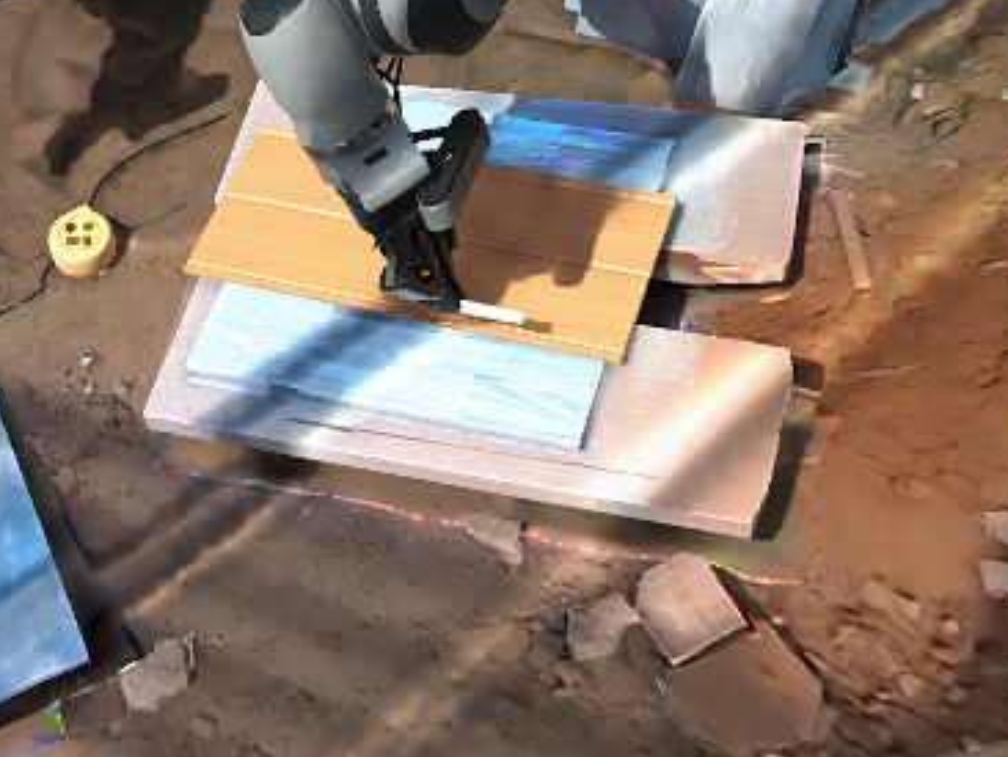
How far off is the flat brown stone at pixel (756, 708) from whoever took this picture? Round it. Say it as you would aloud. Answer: one hundred forty-three centimetres
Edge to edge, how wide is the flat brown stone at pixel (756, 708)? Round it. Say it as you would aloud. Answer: twelve centimetres
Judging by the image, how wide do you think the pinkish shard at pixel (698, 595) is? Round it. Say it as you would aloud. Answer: seven centimetres
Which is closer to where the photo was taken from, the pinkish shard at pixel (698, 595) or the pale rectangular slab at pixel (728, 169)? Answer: the pinkish shard
